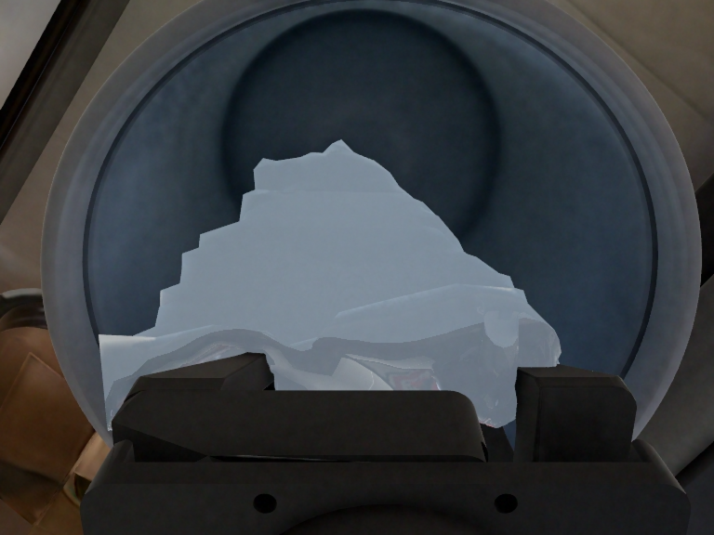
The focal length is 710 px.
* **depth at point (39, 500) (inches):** 23
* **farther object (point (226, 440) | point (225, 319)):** point (225, 319)
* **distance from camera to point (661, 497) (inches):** 5
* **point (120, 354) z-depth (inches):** 8
